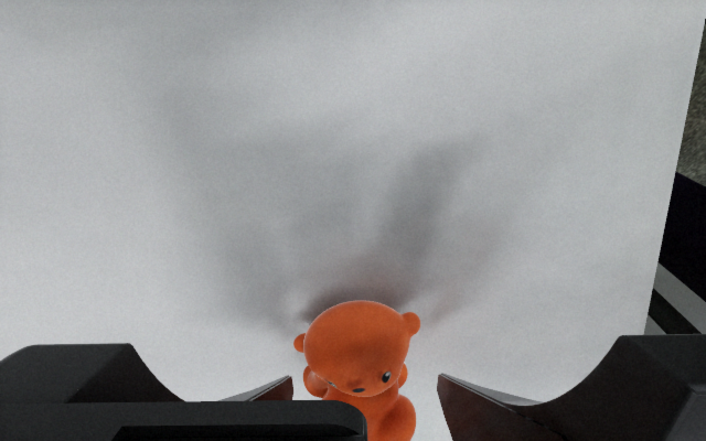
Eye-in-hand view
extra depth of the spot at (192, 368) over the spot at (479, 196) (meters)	0.079
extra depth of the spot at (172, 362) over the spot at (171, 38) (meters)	0.107
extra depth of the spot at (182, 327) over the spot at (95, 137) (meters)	0.068
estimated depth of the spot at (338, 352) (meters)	0.120
